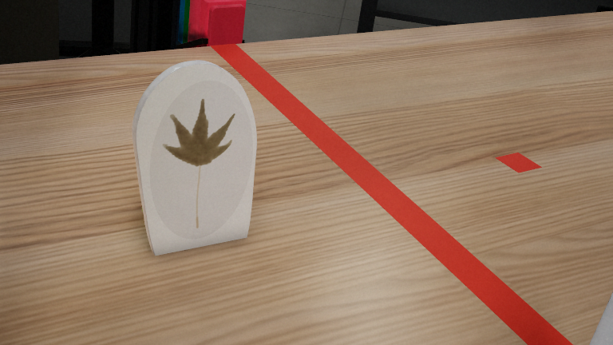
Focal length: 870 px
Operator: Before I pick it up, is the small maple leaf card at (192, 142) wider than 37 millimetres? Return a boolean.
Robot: true
